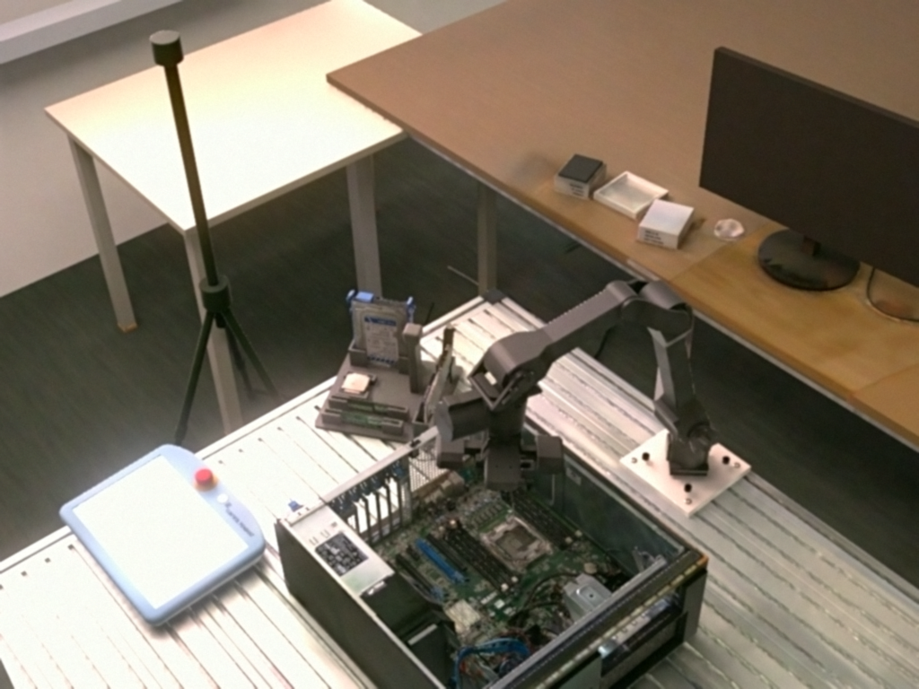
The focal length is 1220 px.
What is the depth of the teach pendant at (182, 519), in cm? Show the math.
Real size ~ 23.0 cm
Endpoints: (103, 570), (229, 489)
Size in the image = sqrt((229 - 103)**2 + (570 - 489)**2) = 150 px
Depth = focal length * real size / size in the image = 1220 * 23.0 / 150 = 187.1 cm
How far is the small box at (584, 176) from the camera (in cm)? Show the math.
Real size ~ 10.4 cm
Endpoints: (560, 170), (602, 181)
Size in the image = sqrt((602 - 560)**2 + (181 - 170)**2) = 43 px
Depth = focal length * real size / size in the image = 1220 * 10.4 / 43 = 295.1 cm
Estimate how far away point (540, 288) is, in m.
3.74
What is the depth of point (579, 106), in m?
3.08
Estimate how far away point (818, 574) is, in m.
1.88
